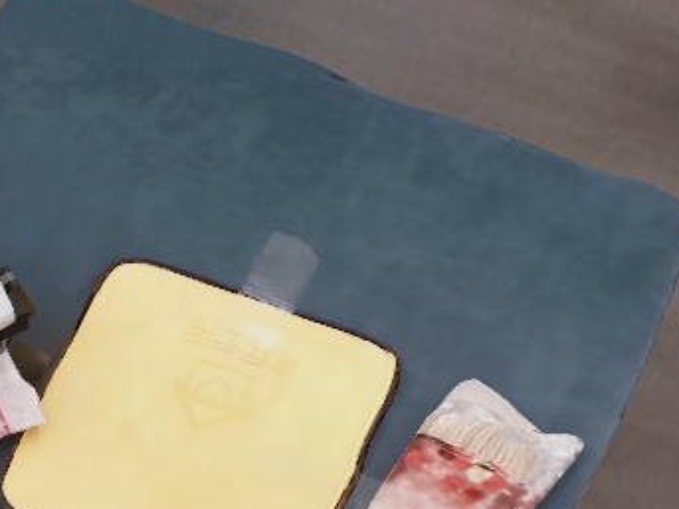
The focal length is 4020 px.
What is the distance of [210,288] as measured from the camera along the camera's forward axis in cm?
364.3

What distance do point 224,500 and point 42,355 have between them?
224 millimetres

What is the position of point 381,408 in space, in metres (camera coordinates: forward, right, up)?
(3.574, 0.037, -0.137)

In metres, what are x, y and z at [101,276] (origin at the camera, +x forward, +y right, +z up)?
(3.649, -0.216, -0.020)

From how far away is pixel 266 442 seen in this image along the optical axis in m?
3.55

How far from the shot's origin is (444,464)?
11.537ft

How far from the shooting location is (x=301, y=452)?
11.640ft

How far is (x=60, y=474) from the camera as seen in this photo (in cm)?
353.2

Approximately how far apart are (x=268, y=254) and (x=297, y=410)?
17.2 cm

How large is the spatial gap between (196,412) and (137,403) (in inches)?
2.13

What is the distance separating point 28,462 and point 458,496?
14.99 inches

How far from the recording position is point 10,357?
11.821 feet

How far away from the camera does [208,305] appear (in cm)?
363.3

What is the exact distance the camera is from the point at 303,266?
3.66m

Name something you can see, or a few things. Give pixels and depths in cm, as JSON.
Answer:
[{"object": "yellow mat", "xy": [240, 440], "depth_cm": 355.4}]
